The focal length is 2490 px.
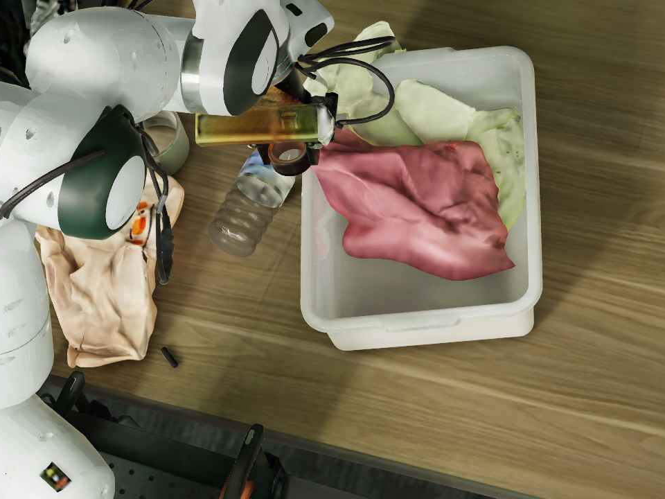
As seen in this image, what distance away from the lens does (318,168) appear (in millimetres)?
2814

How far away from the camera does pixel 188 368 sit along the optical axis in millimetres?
2849

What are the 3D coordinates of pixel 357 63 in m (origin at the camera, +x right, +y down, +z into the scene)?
(0.026, -0.190, 2.541)

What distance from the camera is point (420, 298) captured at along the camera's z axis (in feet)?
9.30

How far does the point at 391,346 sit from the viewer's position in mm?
2801

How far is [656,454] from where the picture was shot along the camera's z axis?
105.58 inches

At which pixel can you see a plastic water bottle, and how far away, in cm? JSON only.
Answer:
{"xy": [265, 195], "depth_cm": 288.8}

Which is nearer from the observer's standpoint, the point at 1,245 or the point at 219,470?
the point at 1,245

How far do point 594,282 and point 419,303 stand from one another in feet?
0.66

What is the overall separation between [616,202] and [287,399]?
1.448 feet

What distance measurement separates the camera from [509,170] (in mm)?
2889

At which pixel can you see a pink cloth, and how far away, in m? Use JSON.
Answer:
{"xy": [455, 194], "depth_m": 2.832}

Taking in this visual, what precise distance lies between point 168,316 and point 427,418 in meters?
0.34

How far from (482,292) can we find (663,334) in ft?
0.70

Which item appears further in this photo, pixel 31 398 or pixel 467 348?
pixel 467 348

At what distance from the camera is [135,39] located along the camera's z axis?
7.321ft

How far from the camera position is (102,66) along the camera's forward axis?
2190mm

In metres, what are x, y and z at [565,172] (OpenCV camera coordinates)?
(0.271, -0.089, 2.891)

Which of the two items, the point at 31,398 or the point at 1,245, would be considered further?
the point at 31,398
